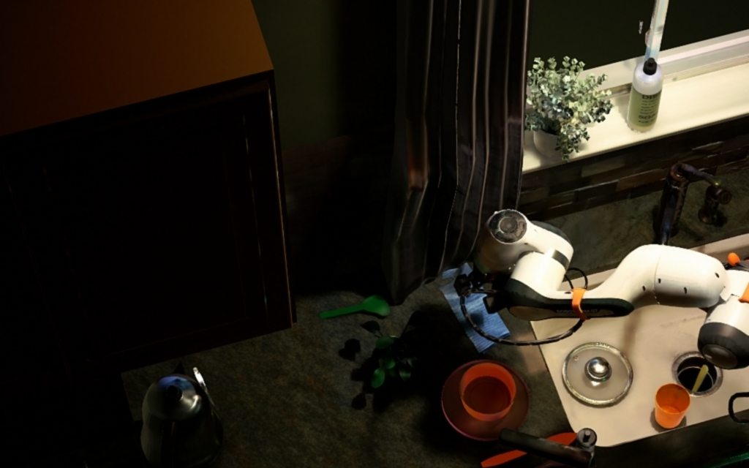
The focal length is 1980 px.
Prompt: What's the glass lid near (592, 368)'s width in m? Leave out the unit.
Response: 0.16

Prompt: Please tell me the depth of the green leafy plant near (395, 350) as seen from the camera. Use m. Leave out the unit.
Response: 4.08

